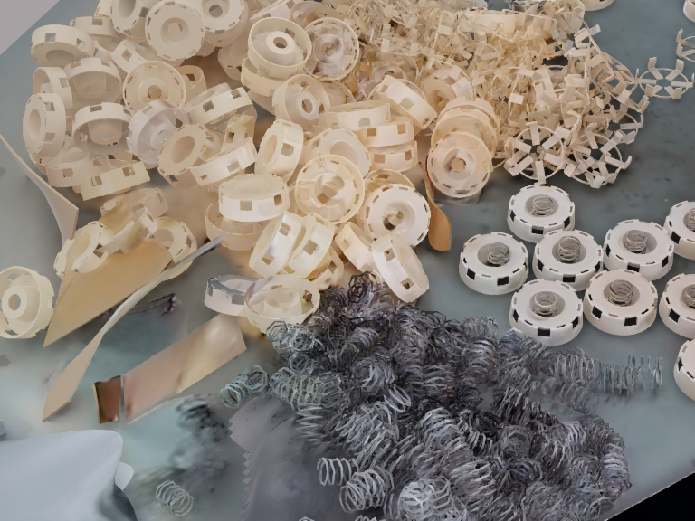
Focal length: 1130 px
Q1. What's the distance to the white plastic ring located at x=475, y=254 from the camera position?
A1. 1.068 m

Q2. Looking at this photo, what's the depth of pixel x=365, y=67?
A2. 1.206 m

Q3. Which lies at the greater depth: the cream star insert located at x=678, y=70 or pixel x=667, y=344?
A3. the cream star insert located at x=678, y=70

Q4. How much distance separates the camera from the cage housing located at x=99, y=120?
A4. 1.123 m

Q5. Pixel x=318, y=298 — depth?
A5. 0.997 m

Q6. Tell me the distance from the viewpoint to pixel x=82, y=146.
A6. 1.148 m

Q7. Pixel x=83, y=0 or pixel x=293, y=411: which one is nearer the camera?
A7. pixel x=293, y=411

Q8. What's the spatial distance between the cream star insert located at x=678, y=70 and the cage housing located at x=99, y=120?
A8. 0.647 m

